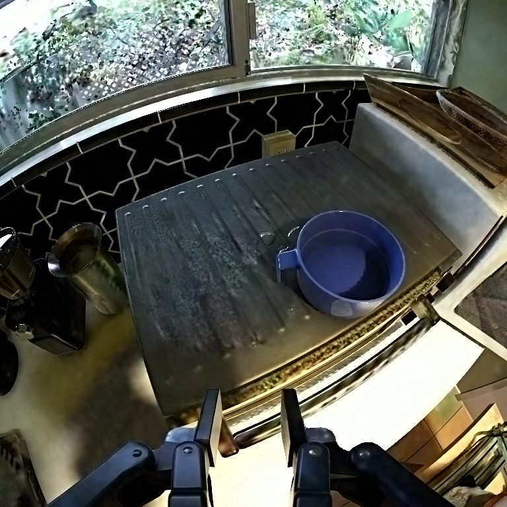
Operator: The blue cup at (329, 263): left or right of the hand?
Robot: right
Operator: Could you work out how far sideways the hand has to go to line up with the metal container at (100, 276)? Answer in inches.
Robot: left 11
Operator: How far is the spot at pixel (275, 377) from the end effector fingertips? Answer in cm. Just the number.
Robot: 10
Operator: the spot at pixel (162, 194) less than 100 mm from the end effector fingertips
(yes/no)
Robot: no
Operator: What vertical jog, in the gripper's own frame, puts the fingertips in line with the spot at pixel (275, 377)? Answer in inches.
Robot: down 2
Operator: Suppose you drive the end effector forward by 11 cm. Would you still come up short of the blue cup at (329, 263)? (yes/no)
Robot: yes
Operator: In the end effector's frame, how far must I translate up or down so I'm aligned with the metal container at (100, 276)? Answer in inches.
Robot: down 1
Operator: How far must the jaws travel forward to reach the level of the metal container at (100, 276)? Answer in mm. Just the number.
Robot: 310
